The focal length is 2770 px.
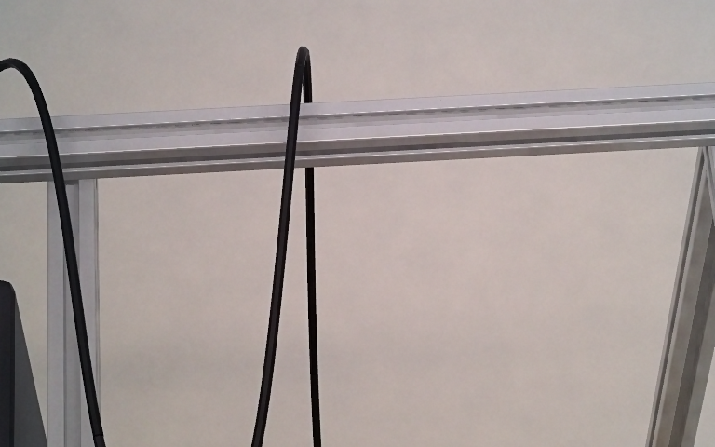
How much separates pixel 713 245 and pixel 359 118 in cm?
19.0

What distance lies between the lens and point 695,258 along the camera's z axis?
1.25 m

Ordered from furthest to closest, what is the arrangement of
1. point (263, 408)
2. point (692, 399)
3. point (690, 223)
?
1. point (692, 399)
2. point (690, 223)
3. point (263, 408)

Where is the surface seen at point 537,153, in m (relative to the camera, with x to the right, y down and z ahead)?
(0.076, -0.030, 1.167)

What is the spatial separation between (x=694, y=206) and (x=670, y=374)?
0.13m

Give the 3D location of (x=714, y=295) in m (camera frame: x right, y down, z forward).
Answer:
(0.164, 0.033, 1.277)

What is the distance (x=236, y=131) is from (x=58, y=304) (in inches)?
4.14

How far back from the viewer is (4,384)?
3.864 ft

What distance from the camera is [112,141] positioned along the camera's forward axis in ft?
3.77

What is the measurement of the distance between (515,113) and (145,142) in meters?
0.15

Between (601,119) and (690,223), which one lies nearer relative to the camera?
(601,119)

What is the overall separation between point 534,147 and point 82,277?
0.645ft

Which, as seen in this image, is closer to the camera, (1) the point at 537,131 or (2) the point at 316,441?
(1) the point at 537,131

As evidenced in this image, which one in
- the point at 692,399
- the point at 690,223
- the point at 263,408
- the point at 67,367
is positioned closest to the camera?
the point at 263,408

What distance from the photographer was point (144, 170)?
116.1 cm

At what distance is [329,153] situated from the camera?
1165 mm

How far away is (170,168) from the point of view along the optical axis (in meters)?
1.16

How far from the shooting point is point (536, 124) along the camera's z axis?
1.15 meters

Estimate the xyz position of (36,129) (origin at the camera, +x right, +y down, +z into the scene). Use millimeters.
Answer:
(-133, -39, 1154)

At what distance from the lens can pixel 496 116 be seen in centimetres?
116.3

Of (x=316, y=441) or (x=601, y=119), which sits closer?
(x=601, y=119)

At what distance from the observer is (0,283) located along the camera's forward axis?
120.4 centimetres

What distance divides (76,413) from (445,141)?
0.19 m
